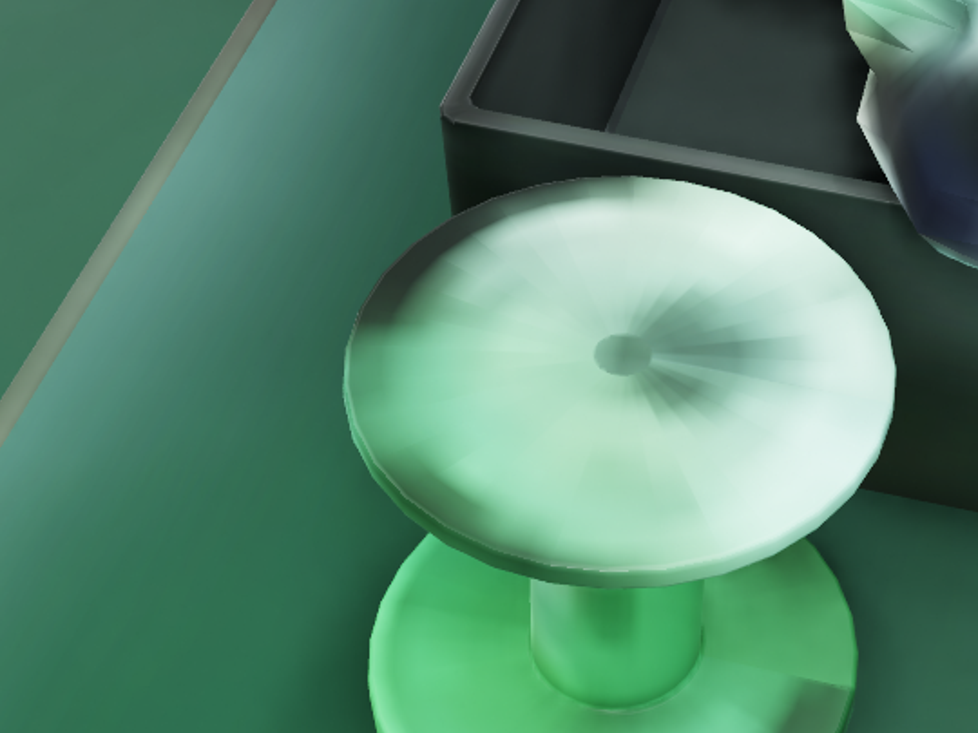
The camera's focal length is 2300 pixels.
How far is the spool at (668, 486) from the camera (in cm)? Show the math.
True size ≈ 5.8 cm
Endpoints: (382, 486), (858, 486)
Size in the image = 858 - 382 = 476 px
Distance = focal length × true size / size in the image = 2300 × 5.8 / 476 = 28.0 cm
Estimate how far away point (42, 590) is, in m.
0.344
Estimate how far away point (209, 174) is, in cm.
41.9
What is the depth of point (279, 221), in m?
0.410
